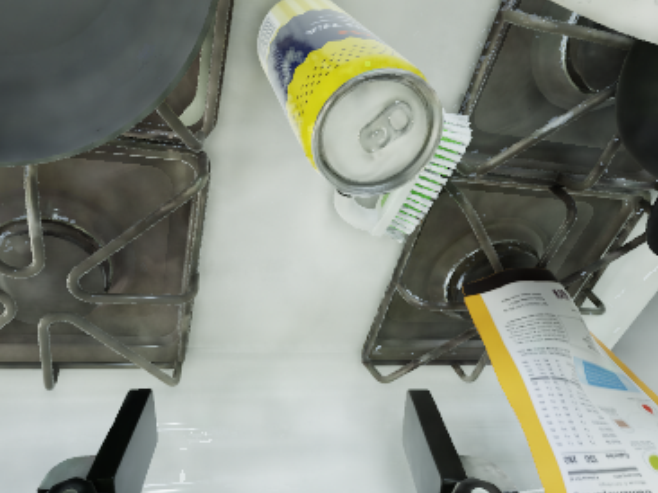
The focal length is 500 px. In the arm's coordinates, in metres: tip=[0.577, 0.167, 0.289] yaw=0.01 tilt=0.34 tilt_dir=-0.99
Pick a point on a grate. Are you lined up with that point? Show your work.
Grate: at (453, 306)
Spot straight below the gripper: (224, 135)
Gap right in the image ≈ 0.180 m
Gap up in the image ≈ -0.152 m
Image right, in the arm's axes = (cos(yaw), sin(yaw)) = (cos(0.01), sin(0.01)) = (1.000, 0.010)
Image up, in the arm's axes = (-sin(yaw), cos(yaw)) = (-0.010, 1.000)
Move = gap right × image right + gap up × image up = 0.180 × (1.000, 0.010) + (-0.152) × (-0.010, 1.000) = (0.182, -0.150) m
Goal = tip + move = (0.577, 0.167) + (0.182, -0.150) = (0.759, 0.017) m
Length of the move = √(0.182² + (-0.150)²) = 0.236 m
Lined up (within 0.02 m)? 0.236 ≥ 0.02, so no
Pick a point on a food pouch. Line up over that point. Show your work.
Food pouch: at (545, 333)
Spot straight below the gripper: (224, 135)
Gap right in the image ≈ 0.216 m
Gap up in the image ≈ -0.126 m
Image right, in the arm's axes = (cos(yaw), sin(yaw)) = (cos(0.01), sin(0.01)) = (1.000, 0.010)
Image up, in the arm's axes = (-sin(yaw), cos(yaw)) = (-0.010, 1.000)
Move = gap right × image right + gap up × image up = 0.216 × (1.000, 0.010) + (-0.126) × (-0.010, 1.000) = (0.217, -0.124) m
Goal = tip + move = (0.577, 0.167) + (0.217, -0.124) = (0.794, 0.043) m
Length of the move = √(0.217² + (-0.124)²) = 0.250 m
Lined up before the move (within 0.02 m)? 0.250 ≥ 0.02, so no
